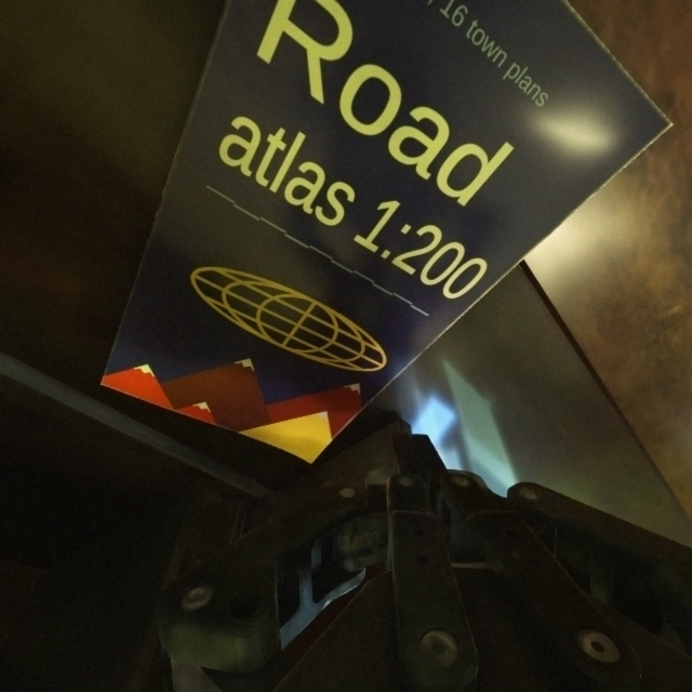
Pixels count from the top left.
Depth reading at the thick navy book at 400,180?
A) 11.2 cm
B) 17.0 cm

A

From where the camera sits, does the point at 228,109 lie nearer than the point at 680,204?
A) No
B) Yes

B

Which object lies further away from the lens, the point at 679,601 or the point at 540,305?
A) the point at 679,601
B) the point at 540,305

B

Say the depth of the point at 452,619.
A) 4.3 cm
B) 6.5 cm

B

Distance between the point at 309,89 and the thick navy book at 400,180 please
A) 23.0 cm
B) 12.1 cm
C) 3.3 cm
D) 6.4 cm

C

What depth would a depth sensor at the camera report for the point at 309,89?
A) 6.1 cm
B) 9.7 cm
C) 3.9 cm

B

